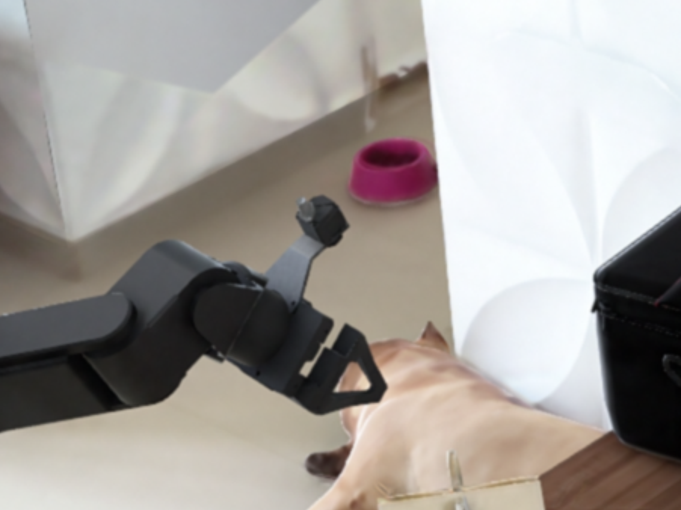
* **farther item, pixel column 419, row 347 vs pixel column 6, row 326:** Pixel column 419, row 347
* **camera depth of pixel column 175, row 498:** 4.0 metres
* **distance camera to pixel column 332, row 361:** 2.0 metres
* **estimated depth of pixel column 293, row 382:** 2.0 metres
